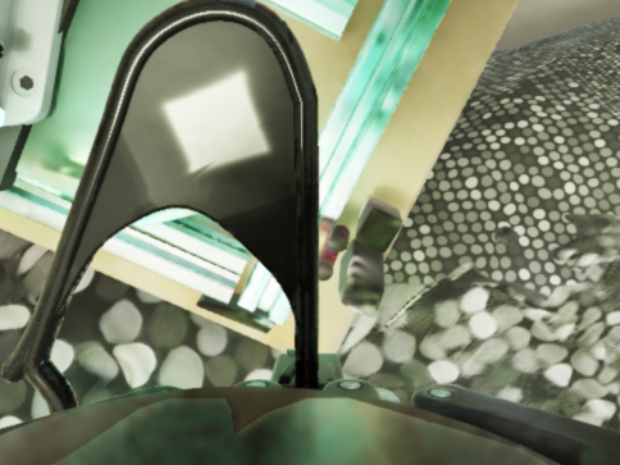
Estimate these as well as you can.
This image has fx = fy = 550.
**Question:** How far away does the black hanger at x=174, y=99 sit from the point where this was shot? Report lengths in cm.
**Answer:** 11.5 centimeters

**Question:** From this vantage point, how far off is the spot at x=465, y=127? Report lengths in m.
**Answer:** 0.542 meters

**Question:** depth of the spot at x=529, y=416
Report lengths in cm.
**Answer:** 9.6 centimeters

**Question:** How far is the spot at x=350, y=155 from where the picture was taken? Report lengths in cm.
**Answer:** 37.5 centimeters

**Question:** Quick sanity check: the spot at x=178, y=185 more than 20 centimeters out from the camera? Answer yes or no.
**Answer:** no

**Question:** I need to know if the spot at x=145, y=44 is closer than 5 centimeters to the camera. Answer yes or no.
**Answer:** no

